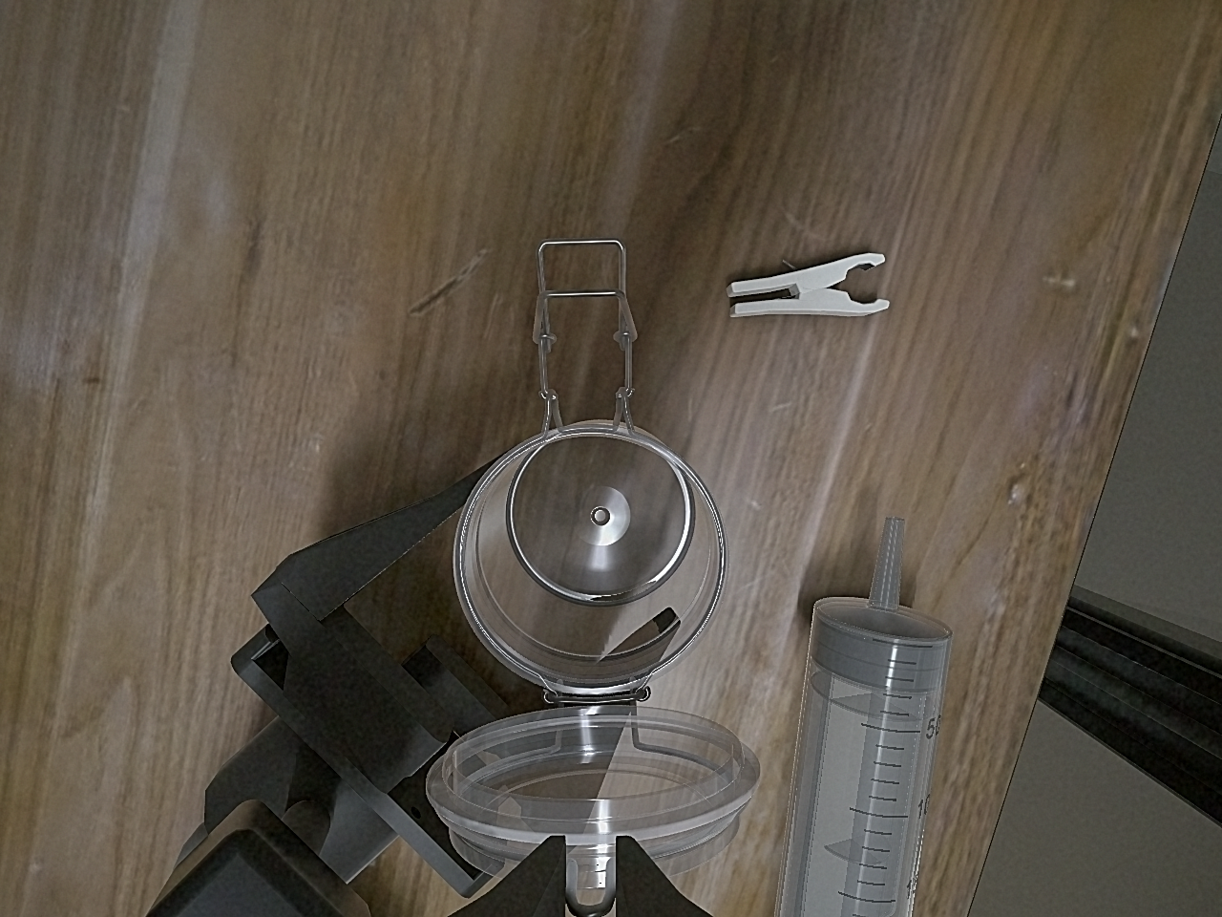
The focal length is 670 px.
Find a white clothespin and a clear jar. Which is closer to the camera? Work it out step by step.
White clothespin: at (811, 292), depth ≈ 25.4 cm
Clear jar: at (661, 767), depth ≈ 18.4 cm
Comparison: 18.4 < 25.4
Answer: clear jar
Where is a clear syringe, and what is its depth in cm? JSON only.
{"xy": [853, 736], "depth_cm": 23.5}
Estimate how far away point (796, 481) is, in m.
0.272
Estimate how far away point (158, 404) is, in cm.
26.8
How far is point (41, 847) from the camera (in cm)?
28.3
